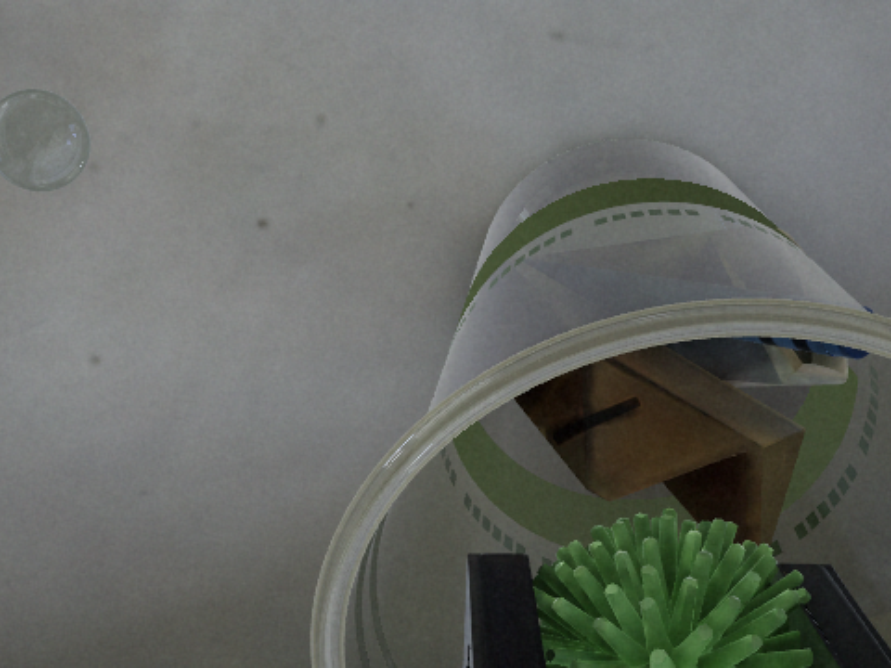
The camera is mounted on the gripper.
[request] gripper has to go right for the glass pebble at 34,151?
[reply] no
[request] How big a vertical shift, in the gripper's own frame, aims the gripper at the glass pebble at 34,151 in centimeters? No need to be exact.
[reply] up by 5 centimetres
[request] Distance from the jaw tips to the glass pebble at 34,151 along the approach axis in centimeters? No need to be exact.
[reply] 9 centimetres
